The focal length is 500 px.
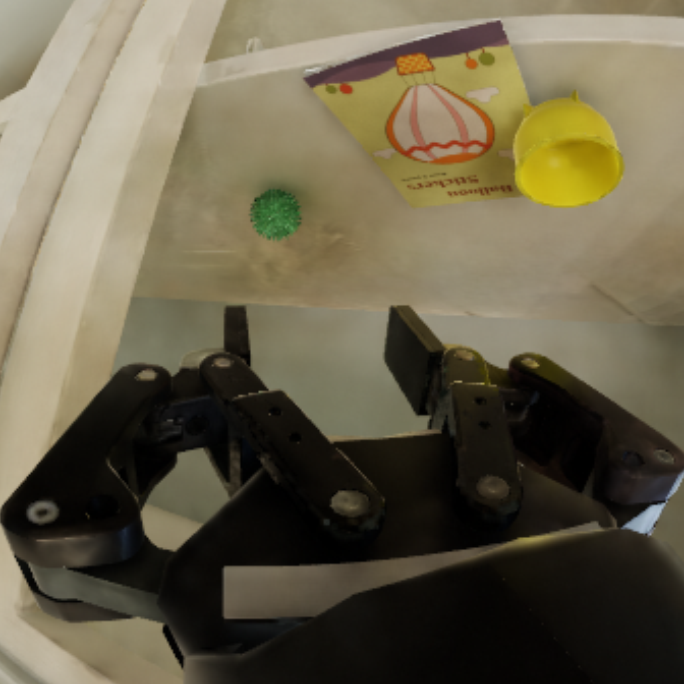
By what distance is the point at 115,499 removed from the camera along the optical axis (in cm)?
7.3

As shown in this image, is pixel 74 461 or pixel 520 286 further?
pixel 520 286

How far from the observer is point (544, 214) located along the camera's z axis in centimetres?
32.6

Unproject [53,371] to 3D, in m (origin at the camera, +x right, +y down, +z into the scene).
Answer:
(-0.118, 0.015, 0.181)

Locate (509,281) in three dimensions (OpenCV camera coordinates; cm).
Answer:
(16.1, -5.3, 45.2)

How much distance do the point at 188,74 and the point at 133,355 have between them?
0.55m

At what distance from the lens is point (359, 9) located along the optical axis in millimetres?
469

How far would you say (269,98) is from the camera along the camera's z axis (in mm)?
247

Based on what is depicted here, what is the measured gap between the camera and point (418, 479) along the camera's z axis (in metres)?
0.09

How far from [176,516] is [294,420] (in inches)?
23.06

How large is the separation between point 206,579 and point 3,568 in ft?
0.55

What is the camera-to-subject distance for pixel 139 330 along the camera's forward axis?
27.99 inches

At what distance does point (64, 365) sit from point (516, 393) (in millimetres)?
167

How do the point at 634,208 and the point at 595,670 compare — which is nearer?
the point at 595,670

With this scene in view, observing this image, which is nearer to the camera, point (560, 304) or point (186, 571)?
point (186, 571)

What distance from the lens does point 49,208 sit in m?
0.21

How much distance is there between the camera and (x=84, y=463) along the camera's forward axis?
79 millimetres
